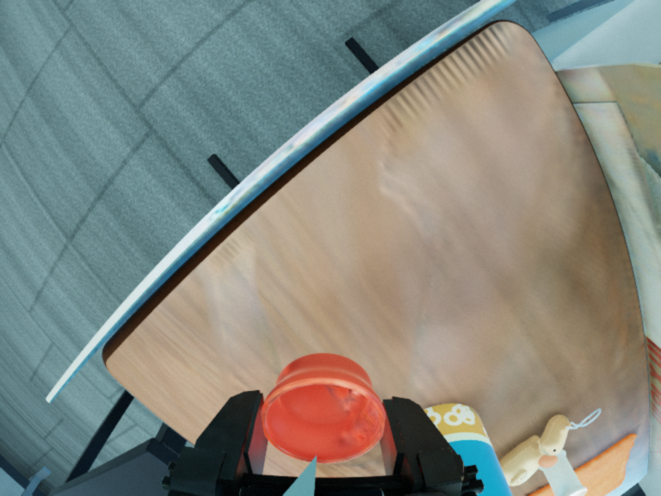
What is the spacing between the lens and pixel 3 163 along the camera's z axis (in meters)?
0.812

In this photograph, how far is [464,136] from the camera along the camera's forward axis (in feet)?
0.472

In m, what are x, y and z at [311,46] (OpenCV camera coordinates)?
(-0.045, -0.493, 0.733)

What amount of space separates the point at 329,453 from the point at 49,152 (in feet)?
3.943

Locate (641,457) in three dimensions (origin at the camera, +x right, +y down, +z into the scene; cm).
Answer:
(41.0, 27.6, 25.2)

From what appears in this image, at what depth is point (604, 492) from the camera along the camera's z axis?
261 mm

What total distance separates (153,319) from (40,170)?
3.668 ft

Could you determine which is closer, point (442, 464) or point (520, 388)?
point (442, 464)

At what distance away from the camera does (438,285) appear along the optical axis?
0.168 meters

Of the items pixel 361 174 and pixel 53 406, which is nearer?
pixel 361 174

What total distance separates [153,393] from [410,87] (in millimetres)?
241

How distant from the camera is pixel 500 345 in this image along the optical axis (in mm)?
181

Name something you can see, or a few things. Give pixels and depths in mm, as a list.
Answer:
- small cream toy (556, 432): 190 mm
- red cup (305, 402): 141 mm

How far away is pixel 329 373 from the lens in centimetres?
11.2

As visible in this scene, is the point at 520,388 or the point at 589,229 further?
the point at 520,388

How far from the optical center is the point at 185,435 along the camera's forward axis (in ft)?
0.696

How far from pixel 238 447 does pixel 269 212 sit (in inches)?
4.05

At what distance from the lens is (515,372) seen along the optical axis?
189mm
